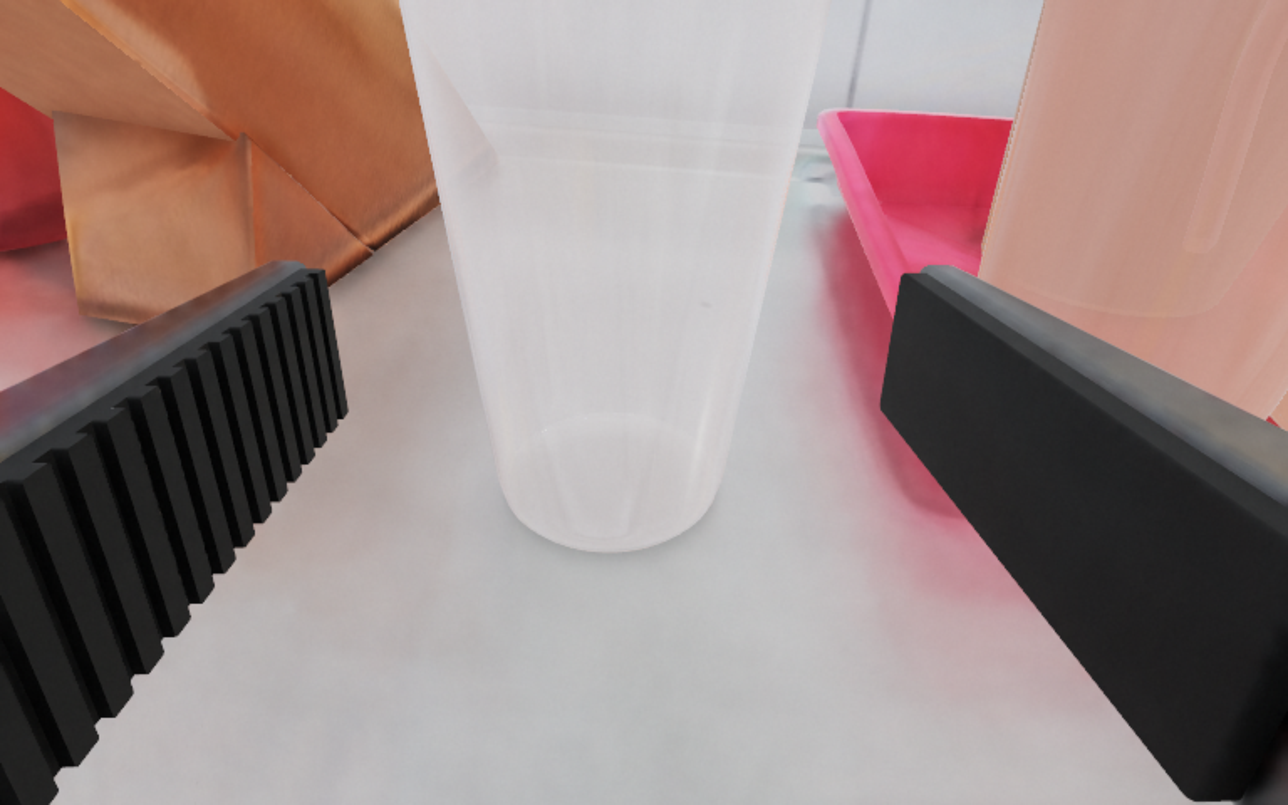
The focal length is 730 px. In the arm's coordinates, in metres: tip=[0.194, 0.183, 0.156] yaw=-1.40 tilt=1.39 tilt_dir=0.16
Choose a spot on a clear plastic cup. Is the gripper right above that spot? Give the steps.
Clear plastic cup: pixel (572, 252)
Where the gripper would land: (611, 629)
Error right in the picture ≈ -0.007 m
Error up in the picture ≈ 0.014 m
Picture right, in the arm's axes = (cos(yaw), sin(yaw)) = (cos(-1.40), sin(-1.40)) = (0.170, -0.985)
Picture up, in the arm's axes = (-sin(yaw), cos(yaw)) = (0.985, 0.170)
Move = error right * picture right + error up * picture up = -0.007 * (0.170, -0.985) + 0.014 * (0.985, 0.170) = (0.013, 0.009) m
Target = tip + move = (0.194, 0.183) + (0.013, 0.009) = (0.207, 0.192) m
Distance to move = sqrt(0.013^2 + 0.009^2) = 0.016 m
Lined up (within 0.02 m)? 0.016 < 0.02, so yes
